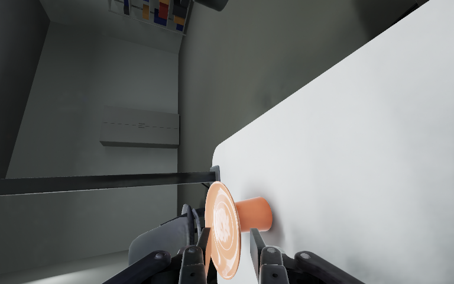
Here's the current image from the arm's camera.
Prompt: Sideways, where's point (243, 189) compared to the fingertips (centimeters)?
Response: Right 2.3 cm

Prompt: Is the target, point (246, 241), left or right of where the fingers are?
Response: Right

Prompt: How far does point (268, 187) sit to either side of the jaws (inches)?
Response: Right 1.9 in

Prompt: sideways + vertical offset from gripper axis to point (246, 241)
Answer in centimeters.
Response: Right 2.5 cm, then down 5.2 cm

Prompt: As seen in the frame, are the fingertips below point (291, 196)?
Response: Yep

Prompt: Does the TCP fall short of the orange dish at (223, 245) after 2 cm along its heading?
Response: Yep

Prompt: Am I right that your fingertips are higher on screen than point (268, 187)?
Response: Nope

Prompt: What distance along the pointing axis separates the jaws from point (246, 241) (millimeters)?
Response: 110 mm

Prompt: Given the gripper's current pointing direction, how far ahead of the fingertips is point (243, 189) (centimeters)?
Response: 11.7 cm

